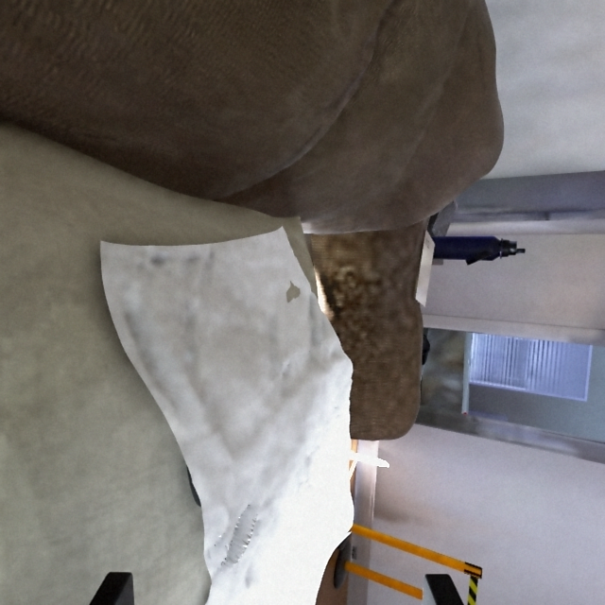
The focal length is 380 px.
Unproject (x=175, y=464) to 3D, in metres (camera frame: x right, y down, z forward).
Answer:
(-0.070, 0.090, 0.210)

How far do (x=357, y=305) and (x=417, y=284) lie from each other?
167mm

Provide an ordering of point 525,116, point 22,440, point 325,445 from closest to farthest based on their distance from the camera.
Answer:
point 22,440 → point 325,445 → point 525,116

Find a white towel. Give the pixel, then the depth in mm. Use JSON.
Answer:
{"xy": [234, 336], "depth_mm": 239}

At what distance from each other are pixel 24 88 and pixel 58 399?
157 millimetres

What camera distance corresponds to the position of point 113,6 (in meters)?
0.178

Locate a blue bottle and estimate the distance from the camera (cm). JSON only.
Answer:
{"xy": [461, 245], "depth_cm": 134.1}

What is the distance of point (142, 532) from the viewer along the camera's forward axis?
0.192 meters

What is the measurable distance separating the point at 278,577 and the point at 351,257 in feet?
2.515

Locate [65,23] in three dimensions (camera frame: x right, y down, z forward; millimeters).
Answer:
(-109, -128, 174)

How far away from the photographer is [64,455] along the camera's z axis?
6.78 inches

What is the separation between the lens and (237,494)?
20.2 centimetres

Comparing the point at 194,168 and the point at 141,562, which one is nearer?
the point at 141,562

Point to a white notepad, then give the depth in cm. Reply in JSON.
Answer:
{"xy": [423, 279], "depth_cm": 104.7}

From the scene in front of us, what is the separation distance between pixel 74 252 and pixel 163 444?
0.110 m

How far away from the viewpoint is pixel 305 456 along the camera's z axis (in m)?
0.298

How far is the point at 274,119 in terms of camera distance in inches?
11.68

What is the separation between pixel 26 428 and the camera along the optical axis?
164 millimetres

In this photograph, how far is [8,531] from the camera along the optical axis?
6.20 inches

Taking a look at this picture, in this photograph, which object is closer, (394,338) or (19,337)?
(19,337)
